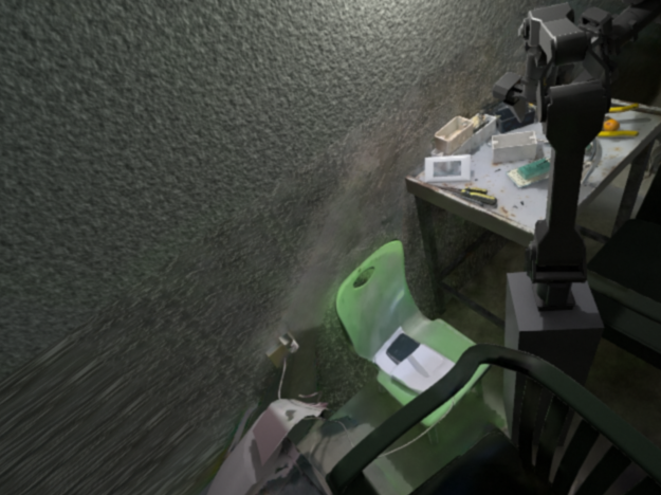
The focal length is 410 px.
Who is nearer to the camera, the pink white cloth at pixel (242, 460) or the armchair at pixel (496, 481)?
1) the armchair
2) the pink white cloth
1) the armchair
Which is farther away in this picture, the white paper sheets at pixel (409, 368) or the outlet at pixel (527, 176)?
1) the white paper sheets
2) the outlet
1) the white paper sheets
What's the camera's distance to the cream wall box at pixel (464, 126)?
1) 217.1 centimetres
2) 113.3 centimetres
2) 113.3 centimetres
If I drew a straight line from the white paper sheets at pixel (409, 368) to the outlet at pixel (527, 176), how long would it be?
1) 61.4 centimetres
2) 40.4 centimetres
1) 61.4 centimetres
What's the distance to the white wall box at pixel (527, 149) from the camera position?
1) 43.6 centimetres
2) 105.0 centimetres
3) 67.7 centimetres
2) 105.0 centimetres
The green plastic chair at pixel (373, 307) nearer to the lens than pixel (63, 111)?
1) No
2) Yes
1) No
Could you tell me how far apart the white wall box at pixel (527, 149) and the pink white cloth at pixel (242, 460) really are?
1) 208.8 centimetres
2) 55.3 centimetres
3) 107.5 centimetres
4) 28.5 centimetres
3) 107.5 centimetres
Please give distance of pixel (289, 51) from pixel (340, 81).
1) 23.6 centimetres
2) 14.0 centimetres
2) 14.0 centimetres
